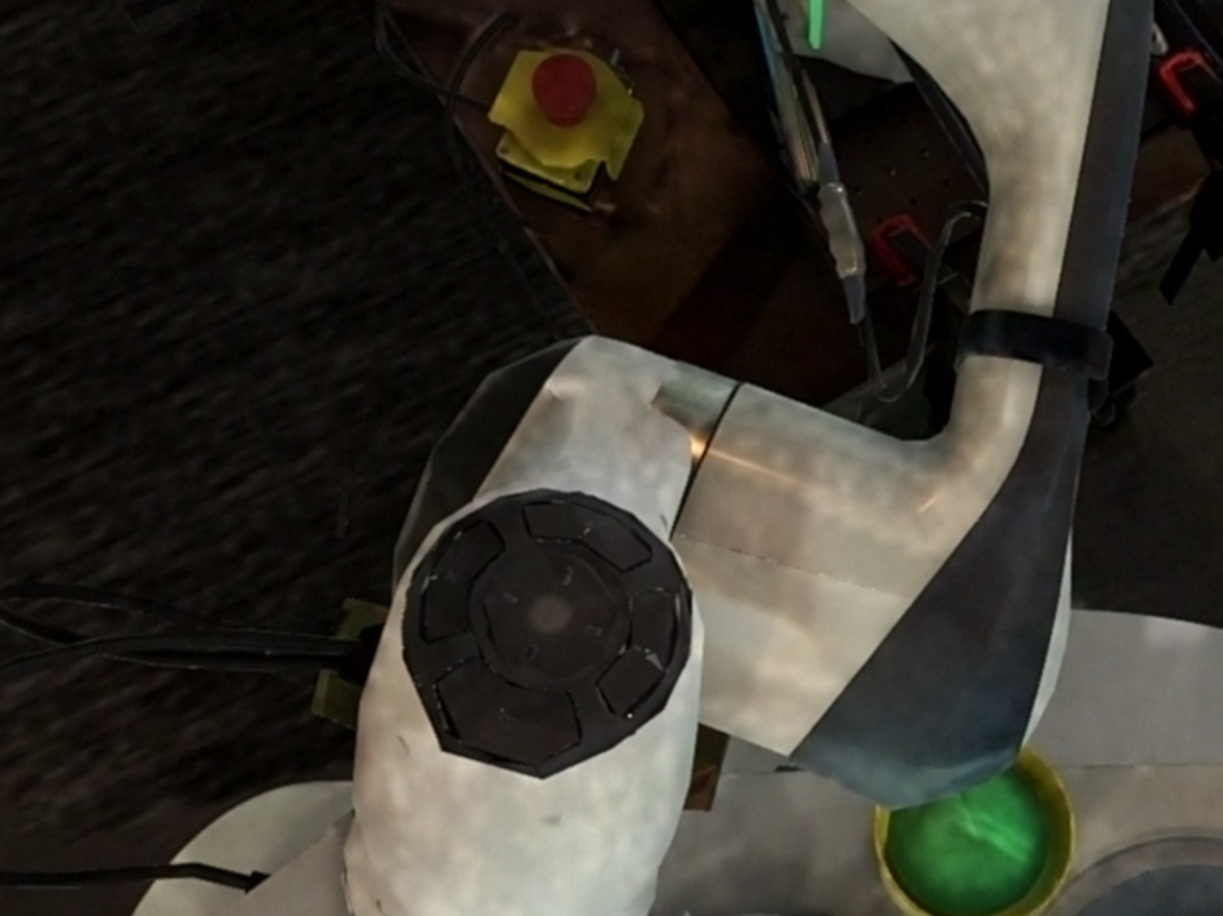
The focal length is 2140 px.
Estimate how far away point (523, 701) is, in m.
0.49
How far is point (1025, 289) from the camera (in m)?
0.59
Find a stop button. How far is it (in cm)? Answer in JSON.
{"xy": [576, 104], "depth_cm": 127.5}
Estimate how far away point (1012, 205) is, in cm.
60.1
